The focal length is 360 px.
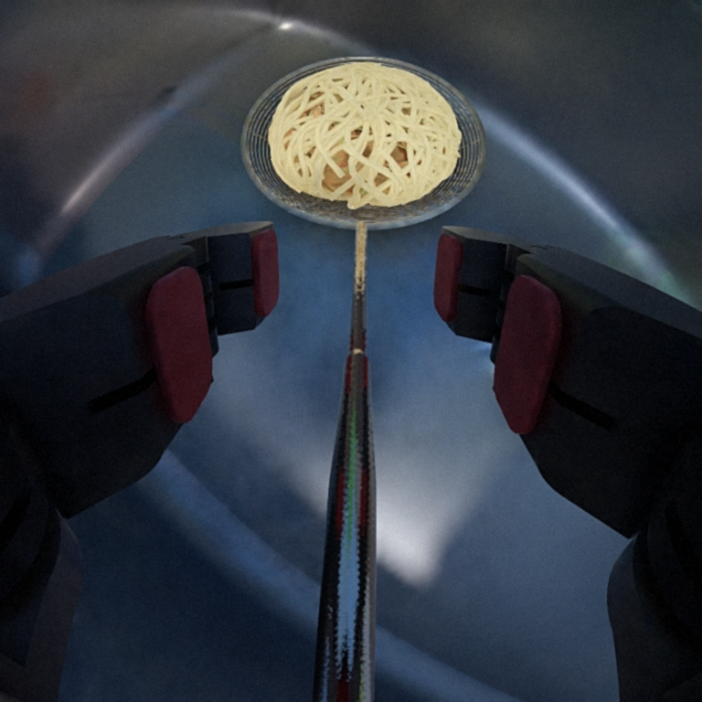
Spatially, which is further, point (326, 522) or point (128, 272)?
point (326, 522)

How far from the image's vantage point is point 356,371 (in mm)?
114

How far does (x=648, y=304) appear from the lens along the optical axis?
49 millimetres

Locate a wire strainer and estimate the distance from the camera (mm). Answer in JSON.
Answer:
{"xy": [352, 565], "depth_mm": 69}

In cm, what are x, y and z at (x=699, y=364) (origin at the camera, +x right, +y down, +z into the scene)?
(5.3, 0.2, 3.6)

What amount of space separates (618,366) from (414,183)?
0.621ft

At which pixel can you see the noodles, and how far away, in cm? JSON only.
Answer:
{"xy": [409, 143], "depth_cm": 19.4}

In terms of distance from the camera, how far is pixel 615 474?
5.1 centimetres

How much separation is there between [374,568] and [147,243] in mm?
112

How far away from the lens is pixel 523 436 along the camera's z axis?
0.075 metres

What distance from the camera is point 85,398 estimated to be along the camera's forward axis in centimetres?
5.1

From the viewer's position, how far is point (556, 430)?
0.202ft

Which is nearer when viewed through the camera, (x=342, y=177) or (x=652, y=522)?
(x=652, y=522)

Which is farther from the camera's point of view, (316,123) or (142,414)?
(316,123)

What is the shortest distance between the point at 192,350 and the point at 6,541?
60 millimetres

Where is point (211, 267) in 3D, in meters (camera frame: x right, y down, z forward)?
(-0.050, -0.030, 0.118)

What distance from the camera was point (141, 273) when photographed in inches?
2.42

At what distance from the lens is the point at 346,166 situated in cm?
20.2

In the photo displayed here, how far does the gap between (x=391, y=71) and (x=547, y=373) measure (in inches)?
10.11
